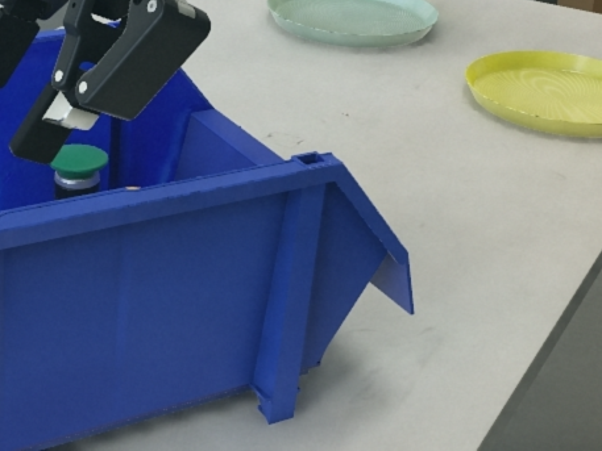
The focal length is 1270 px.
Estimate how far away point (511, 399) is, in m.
0.773
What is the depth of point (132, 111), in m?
0.528
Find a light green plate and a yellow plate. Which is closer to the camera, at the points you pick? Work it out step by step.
Light green plate: pixel (299, 15), depth ~ 140.5 cm
Yellow plate: pixel (578, 97), depth ~ 122.0 cm
Compare the depths: 122.0 < 140.5
Closer: yellow plate
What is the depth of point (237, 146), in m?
0.849
